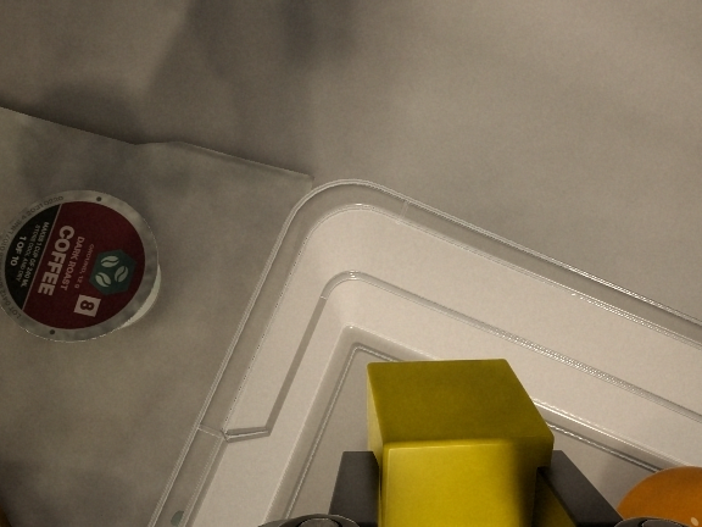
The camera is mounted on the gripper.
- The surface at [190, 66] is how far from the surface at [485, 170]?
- Looks like 135 millimeters.
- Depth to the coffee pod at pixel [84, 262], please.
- It's roughly 212 millimeters from the lens.
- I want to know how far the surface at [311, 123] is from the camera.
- Looks like 278 millimeters.
